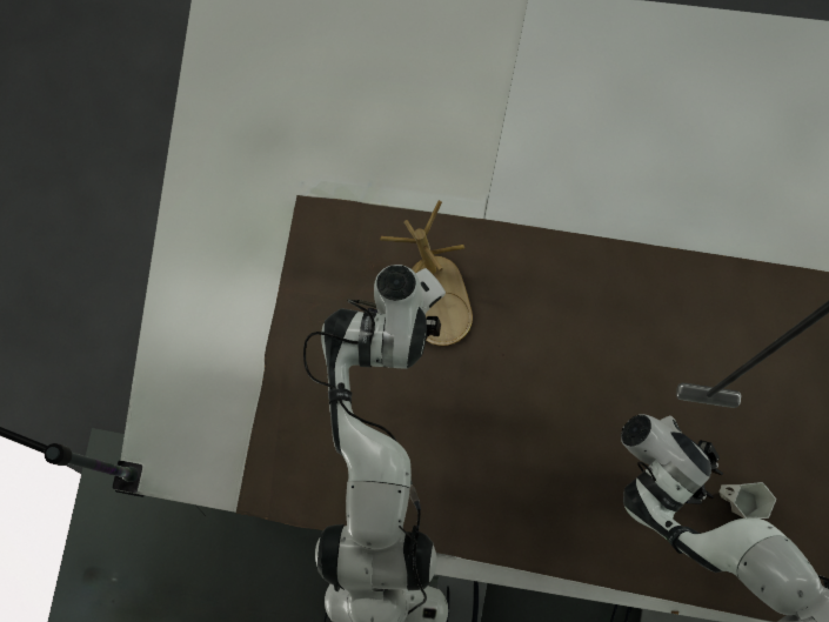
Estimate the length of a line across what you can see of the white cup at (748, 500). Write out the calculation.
True span ≈ 11.1 cm
Opposite edges: (726, 500), (776, 500)
Apparent span = 776 - 726 = 50 px
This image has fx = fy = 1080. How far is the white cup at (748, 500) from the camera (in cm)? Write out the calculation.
Distance from the camera = focal length × true span / apparent span = 1080 × 11.1 / 50 = 239.8 cm
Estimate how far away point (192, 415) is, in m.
2.61
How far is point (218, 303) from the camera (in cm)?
265.0
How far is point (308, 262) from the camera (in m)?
2.63
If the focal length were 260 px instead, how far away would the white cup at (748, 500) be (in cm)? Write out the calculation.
Distance from the camera = focal length × true span / apparent span = 260 × 11.1 / 50 = 57.7 cm
